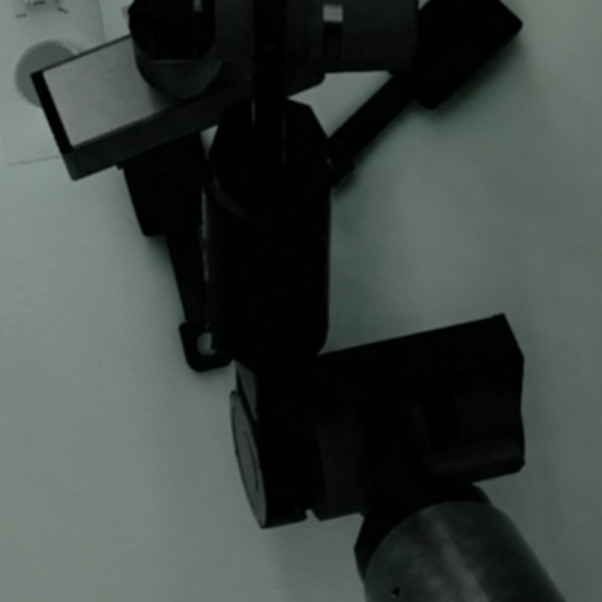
Depth reading at point [357, 287]? Reply in plain English.

The distance between the lens and point [357, 287] is 4.9 ft.

What's farther from the viewpoint: point [367, 15] or point [157, 529]? Reply in plain English.

In this photo, of point [367, 15] and point [157, 529], the more distant one is point [157, 529].

Is it the case that point [218, 452] is closer to the camera than point [309, 111]? Answer yes or no.

no

Please tell me the depth of point [52, 563] as seen from the camera. Reply in plain English.

The z-distance from the camera to point [52, 563] is 4.9 ft.

Find the distance between point [157, 529] and point [309, 111]. Reply in plain English.

The distance from point [157, 529] to point [309, 111] is 1.2 ft.

Quick one: depth of point [348, 180]? Reply in plain English.

From where the picture was taken, point [348, 180] is about 5.0 ft away.

Using depth, how far is point [357, 287] from point [348, 180]? Reply in plain English.

Going straight from point [357, 287] to point [348, 180] covers 0.2 ft.

